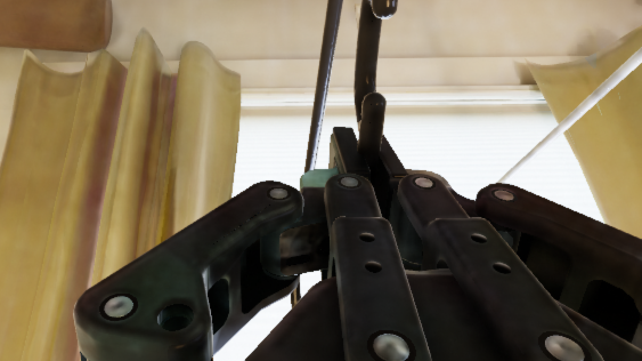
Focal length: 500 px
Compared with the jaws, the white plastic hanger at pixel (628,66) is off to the right.
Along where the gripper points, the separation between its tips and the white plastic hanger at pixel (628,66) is 15 centimetres.
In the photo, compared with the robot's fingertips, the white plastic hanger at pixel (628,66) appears higher.
